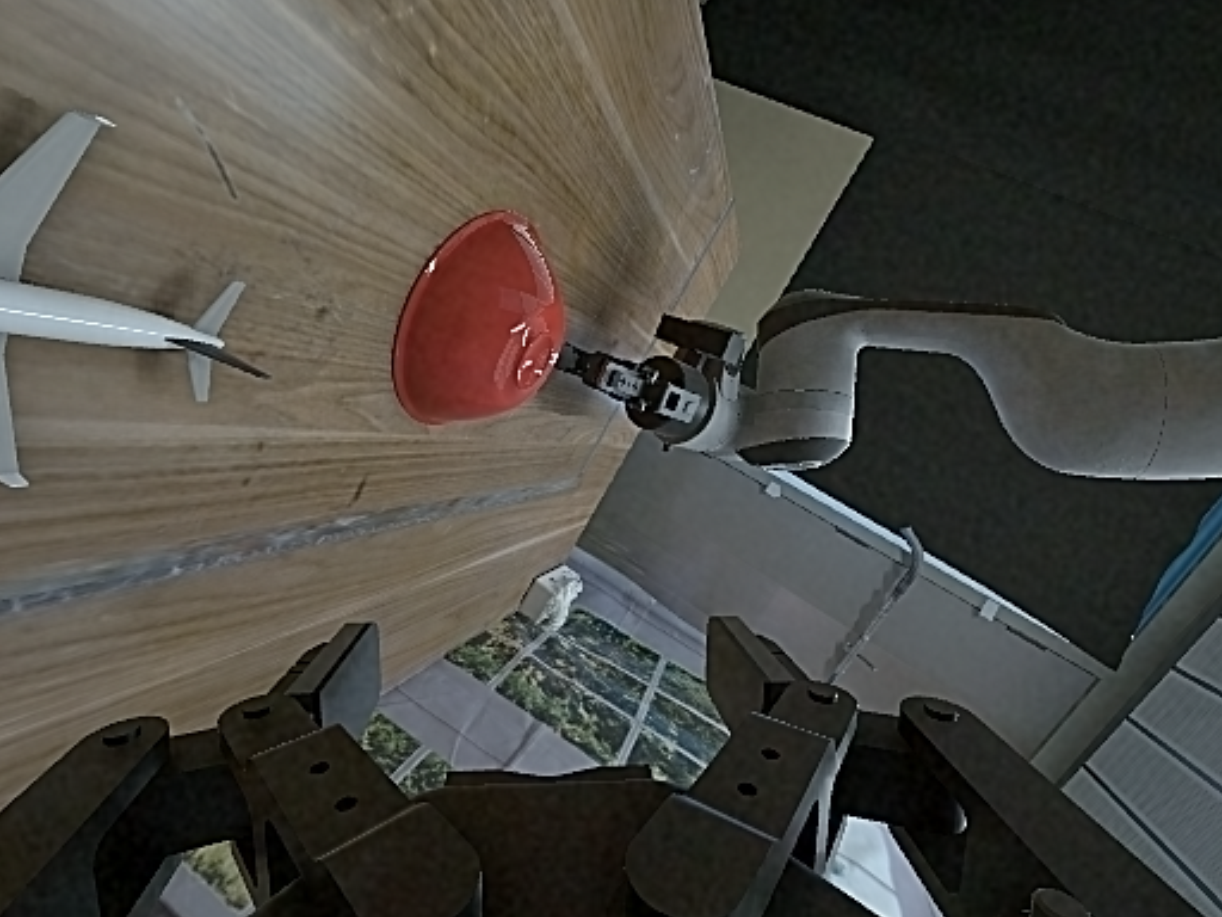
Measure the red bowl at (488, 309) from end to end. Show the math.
Physical size ≈ 13.4 cm
Opposite edges: (478, 214), (478, 419)
Size in the image = 419 − 214 = 205 px
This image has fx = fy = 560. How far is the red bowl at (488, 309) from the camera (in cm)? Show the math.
Depth = focal length × physical size / size in the image = 560 × 13.4 / 205 = 36.6 cm
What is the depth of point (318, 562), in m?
0.408
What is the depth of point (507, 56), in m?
0.303
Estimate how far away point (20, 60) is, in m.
0.157
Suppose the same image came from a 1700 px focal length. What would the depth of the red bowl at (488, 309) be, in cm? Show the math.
Depth = focal length × physical size / size in the image = 1700 × 13.4 / 205 = 111.1 cm
